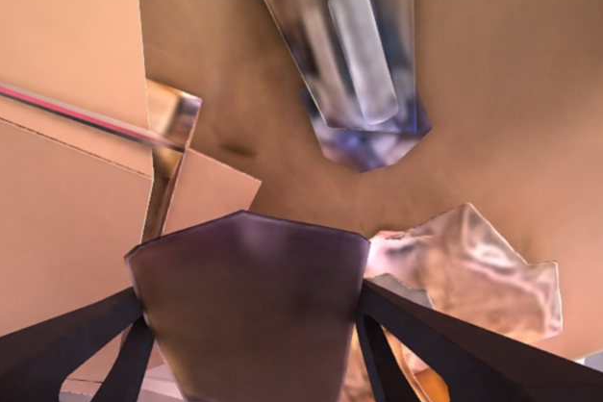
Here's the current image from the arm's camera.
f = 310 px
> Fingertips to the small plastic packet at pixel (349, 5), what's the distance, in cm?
16.9 centimetres
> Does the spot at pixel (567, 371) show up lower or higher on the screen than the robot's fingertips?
lower
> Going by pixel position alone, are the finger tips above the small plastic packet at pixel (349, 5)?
no
